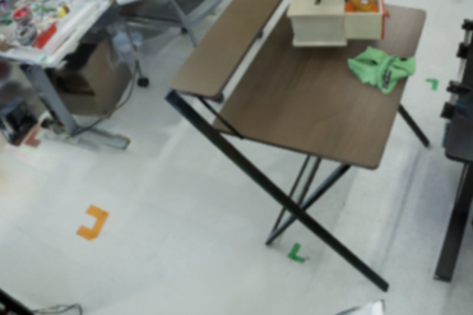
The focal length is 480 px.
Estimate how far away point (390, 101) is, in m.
1.23
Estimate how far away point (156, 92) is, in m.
2.44
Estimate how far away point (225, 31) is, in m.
1.32
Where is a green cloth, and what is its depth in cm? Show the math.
Location: (372, 69)
Edges: (348, 63), (404, 76)
Size in pixels = sqrt((404 - 348)^2 + (76 - 63)^2) = 57 px
Physical size ≈ 15.6 cm
Distance = focal length * physical size / size in pixels = 480 * 15.6 / 57 = 131.4 cm
